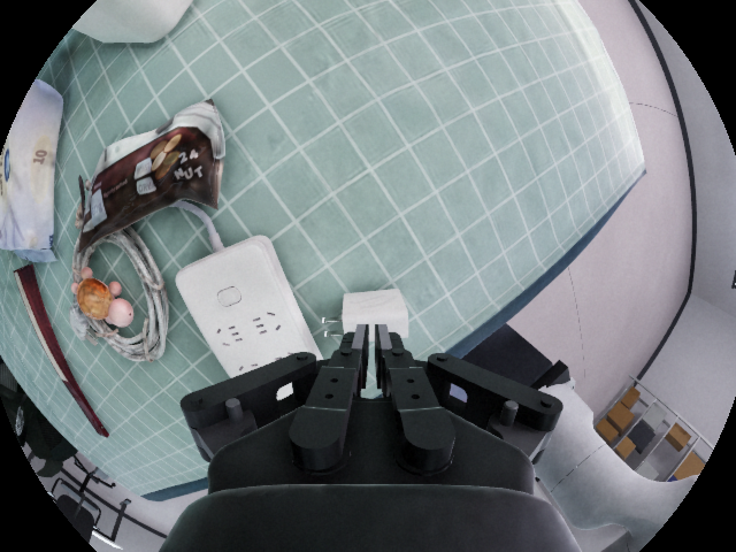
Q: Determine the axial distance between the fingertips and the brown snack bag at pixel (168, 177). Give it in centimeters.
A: approximately 1.8 cm
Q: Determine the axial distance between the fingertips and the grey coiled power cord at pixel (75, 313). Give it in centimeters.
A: approximately 2.2 cm
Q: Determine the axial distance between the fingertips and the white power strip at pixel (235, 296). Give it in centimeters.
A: approximately 4.7 cm
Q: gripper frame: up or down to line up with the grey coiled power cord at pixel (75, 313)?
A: down
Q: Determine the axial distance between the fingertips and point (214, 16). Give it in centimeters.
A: approximately 2.9 cm
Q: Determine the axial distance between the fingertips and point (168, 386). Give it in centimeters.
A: approximately 7.6 cm
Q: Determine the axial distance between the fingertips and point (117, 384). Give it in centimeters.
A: approximately 6.0 cm
